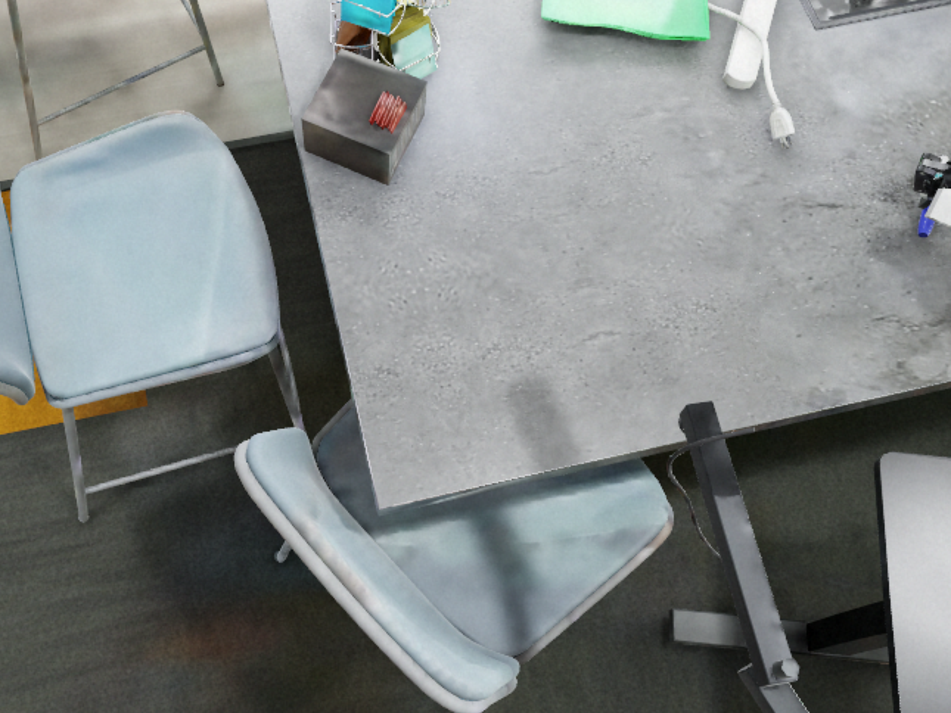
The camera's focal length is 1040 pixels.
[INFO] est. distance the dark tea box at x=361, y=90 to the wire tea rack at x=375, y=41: 0.16 metres
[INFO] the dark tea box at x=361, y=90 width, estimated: 0.15 metres
